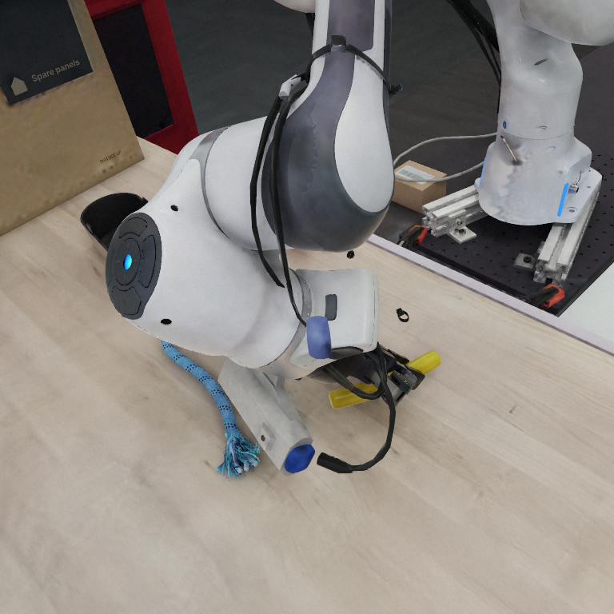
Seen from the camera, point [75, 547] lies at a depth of 588 mm.
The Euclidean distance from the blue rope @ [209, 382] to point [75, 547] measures 215 mm.
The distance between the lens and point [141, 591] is 549 mm.
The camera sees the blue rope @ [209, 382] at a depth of 706 mm.
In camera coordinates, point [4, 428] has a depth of 709 mm.
